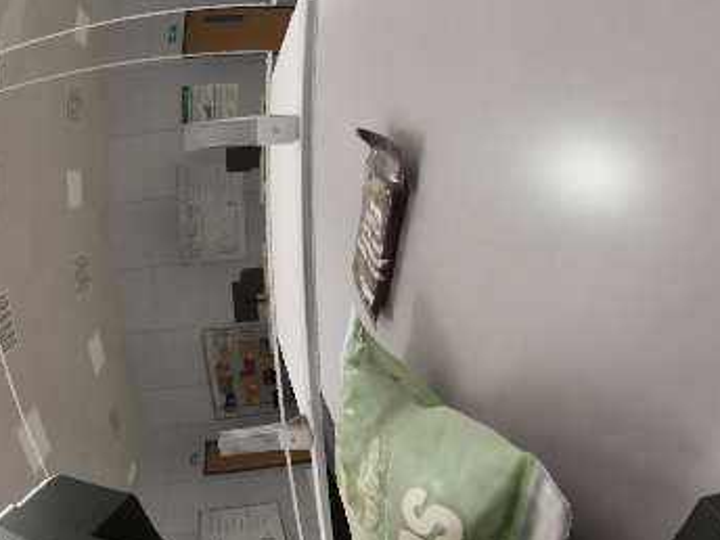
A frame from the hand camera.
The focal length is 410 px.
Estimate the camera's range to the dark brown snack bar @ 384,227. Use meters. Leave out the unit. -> 0.254
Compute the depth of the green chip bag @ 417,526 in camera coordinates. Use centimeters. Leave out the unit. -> 10.4
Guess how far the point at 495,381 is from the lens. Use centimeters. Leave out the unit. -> 16.6
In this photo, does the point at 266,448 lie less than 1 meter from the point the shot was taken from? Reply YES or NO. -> YES
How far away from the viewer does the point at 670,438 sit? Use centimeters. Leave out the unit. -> 8.0
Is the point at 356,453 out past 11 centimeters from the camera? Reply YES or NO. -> YES
